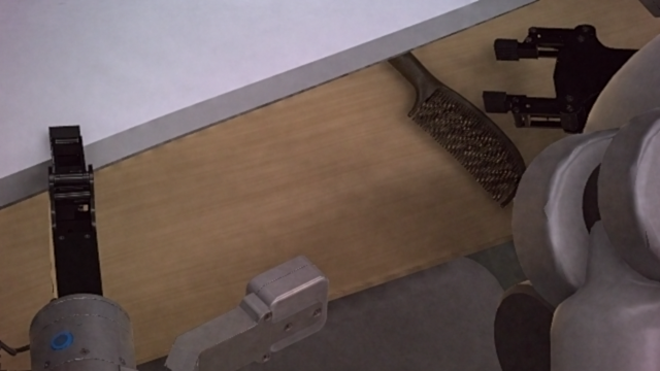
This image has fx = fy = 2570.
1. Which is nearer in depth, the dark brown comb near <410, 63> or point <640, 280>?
Point <640, 280>.
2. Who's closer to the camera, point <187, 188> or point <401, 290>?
Point <187, 188>.
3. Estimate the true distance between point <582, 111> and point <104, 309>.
About 2 feet.
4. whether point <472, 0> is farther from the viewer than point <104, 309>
Yes.
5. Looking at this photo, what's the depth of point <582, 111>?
About 6 feet.
